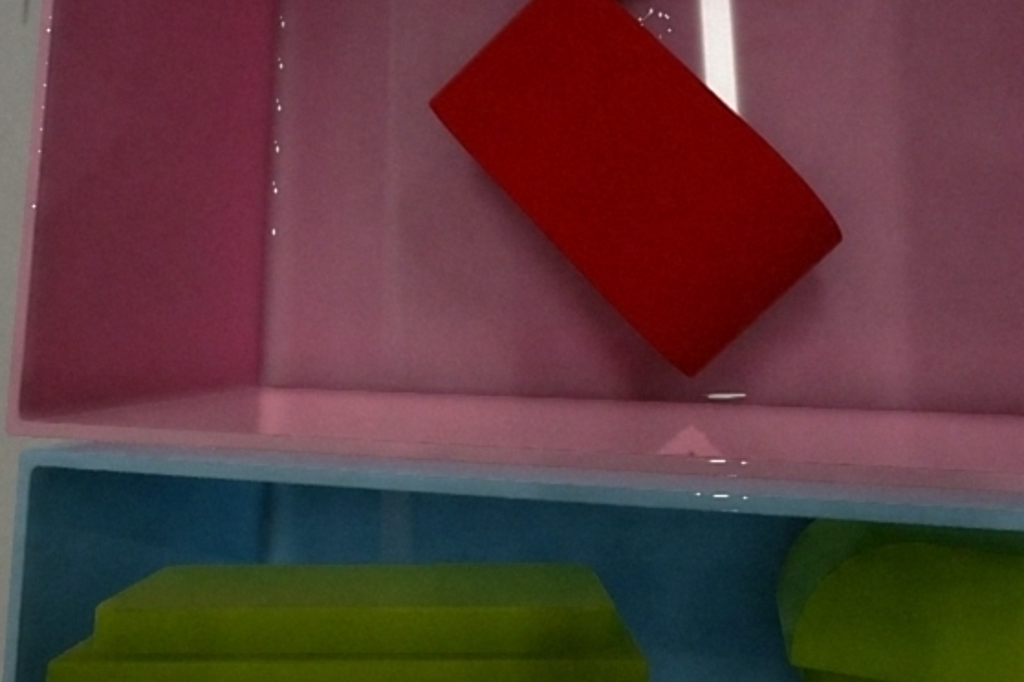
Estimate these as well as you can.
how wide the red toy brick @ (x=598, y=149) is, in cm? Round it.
3
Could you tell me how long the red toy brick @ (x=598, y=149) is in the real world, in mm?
60
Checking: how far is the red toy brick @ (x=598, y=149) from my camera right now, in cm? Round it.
13
